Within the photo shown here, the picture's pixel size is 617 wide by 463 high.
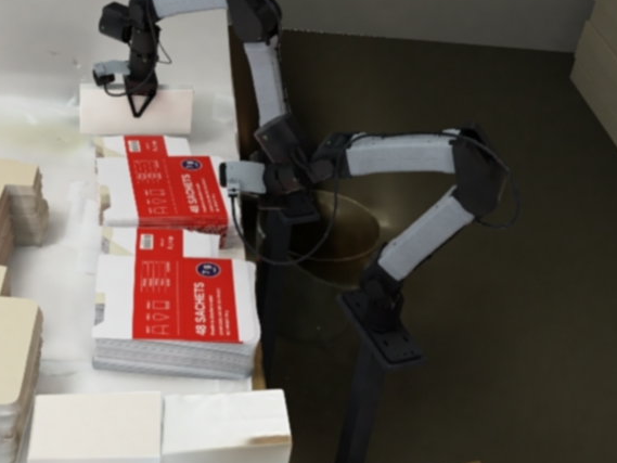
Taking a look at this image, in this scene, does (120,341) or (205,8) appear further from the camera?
(205,8)

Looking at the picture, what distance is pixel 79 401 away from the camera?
3.821 feet

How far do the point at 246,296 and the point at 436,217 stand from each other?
1.176ft

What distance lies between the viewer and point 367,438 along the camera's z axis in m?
1.914

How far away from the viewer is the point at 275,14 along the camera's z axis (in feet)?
5.994

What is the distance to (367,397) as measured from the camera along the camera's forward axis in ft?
6.024

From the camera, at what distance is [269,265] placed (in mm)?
2177

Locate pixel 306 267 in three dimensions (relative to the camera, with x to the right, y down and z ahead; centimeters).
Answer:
(-0.6, 10.2, 275.9)

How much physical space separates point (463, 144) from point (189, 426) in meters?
0.620

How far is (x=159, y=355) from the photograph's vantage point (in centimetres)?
158.0

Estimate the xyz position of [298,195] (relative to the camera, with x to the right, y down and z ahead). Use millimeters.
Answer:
(-21, -76, 2071)

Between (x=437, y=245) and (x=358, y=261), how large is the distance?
1188mm

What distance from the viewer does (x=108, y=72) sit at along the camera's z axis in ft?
6.731

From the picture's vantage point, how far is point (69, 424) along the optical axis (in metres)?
1.134

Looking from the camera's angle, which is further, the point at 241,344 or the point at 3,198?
the point at 3,198

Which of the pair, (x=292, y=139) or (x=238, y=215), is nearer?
(x=292, y=139)

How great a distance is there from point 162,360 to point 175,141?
2.136 feet
